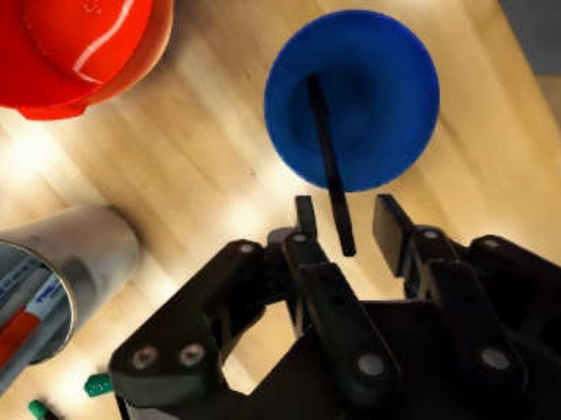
Euclidean distance the black pen at (320, 117) to the spot at pixel (208, 29): 10.9 cm
the black pen at (320, 117) observed depth: 20.5 cm
depth to the thin light gray pen at (16, 365): 18.8 cm
the spot at pixel (208, 29) camera distance: 24.6 cm
distance the white orange-red pen at (18, 277) to the thin light gray pen at (16, 365): 5.8 cm
excess range of the spot at pixel (92, 255) relative to the spot at pixel (552, 296): 11.7 cm
estimated 3D distance, the spot at pixel (221, 286) to the spot at pixel (143, 35): 13.7 cm
measured depth of the spot at pixel (76, 25): 24.2 cm
